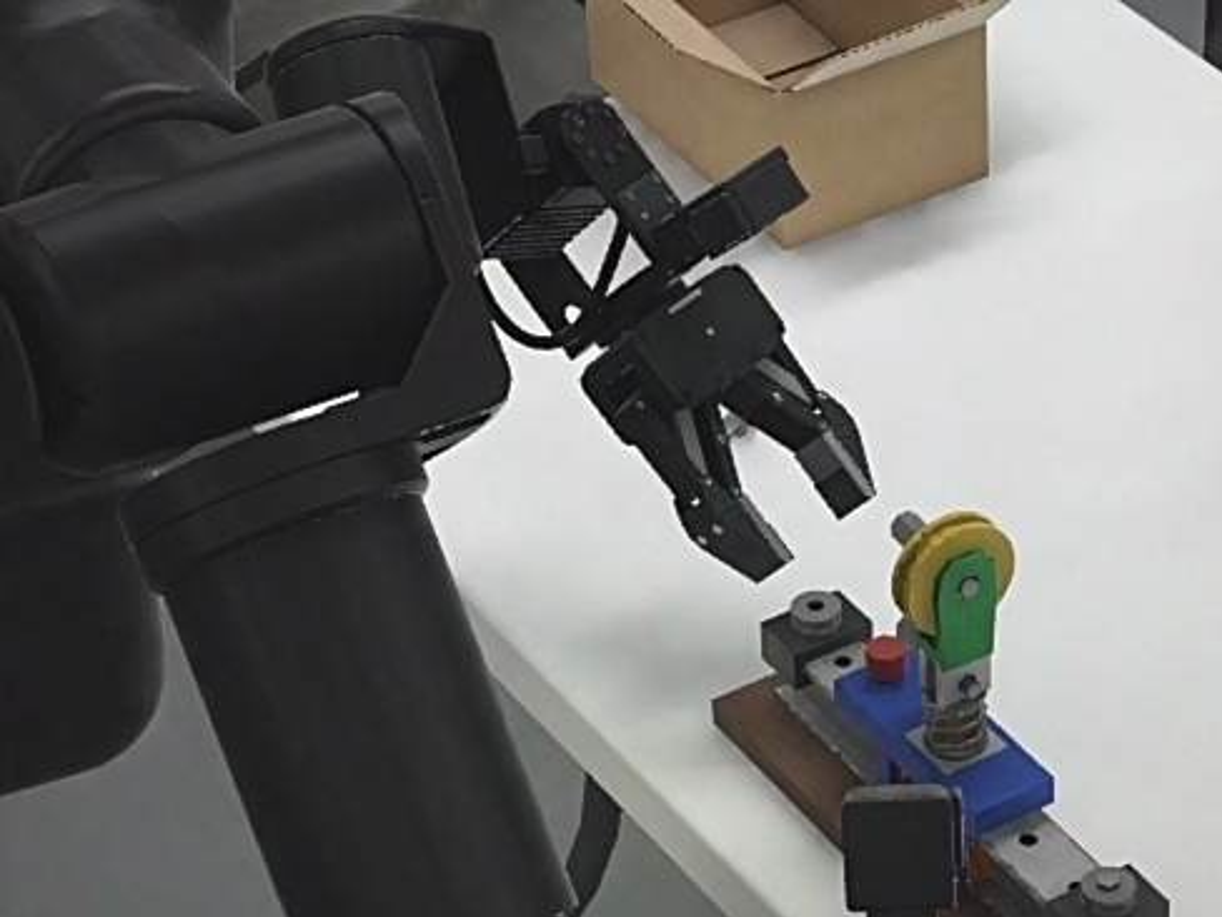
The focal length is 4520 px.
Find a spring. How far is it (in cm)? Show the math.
Position in the image: (975, 745)
Opposite edges: (924, 724), (989, 724)
Size in pixels = 989 - 924 = 65 px
Physical size ≈ 3.0 cm
Depth = focal length * physical size / size in pixels = 4520 * 3.0 / 65 = 208.6 cm
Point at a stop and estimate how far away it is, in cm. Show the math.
Position in the image: (797, 635)
Opposite edges: (769, 665), (853, 602)
Size in pixels = sqrt((853 - 769)^2 + (665 - 602)^2) = 105 px
Physical size ≈ 5.0 cm
Depth = focal length * physical size / size in pixels = 4520 * 5.0 / 105 = 215.2 cm
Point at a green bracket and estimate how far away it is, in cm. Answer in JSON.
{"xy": [967, 630], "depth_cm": 197.1}
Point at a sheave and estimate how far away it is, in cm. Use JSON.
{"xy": [915, 572], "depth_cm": 194.2}
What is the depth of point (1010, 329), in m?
2.40
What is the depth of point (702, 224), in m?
2.03
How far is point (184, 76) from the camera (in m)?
1.40
